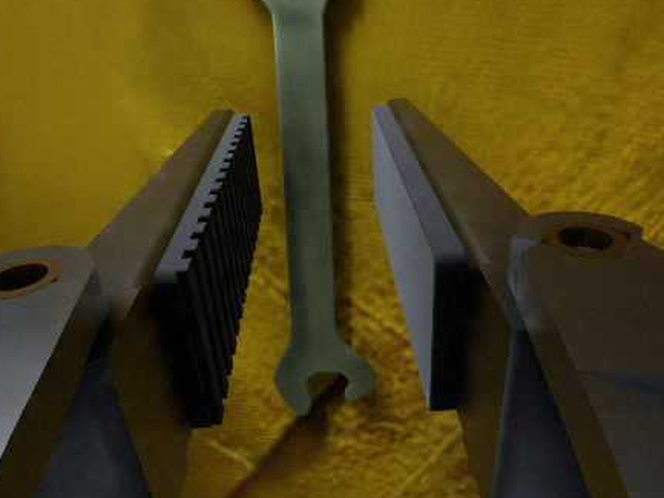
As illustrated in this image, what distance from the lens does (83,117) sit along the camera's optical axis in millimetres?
134

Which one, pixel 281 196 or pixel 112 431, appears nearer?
pixel 112 431

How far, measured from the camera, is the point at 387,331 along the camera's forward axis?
0.479 ft

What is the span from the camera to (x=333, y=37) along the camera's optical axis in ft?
0.429

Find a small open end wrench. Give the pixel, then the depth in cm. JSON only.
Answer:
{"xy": [316, 304], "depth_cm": 14.0}

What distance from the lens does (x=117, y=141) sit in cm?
13.5

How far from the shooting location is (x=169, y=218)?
0.061 metres

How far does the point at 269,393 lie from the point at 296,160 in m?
0.063

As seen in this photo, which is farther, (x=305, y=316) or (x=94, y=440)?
(x=305, y=316)

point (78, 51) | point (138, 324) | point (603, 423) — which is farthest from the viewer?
point (78, 51)

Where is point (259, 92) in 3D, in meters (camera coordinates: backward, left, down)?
(-0.133, 0.017, -0.037)

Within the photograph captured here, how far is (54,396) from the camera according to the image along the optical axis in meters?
0.032

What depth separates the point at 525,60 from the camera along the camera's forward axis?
0.436 ft

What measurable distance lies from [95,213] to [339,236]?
0.061 metres

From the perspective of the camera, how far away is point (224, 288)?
6.9 centimetres

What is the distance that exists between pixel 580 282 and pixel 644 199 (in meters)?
0.124

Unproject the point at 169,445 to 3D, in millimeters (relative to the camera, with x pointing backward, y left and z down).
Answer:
(-52, 15, 19)

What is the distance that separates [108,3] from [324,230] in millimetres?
71
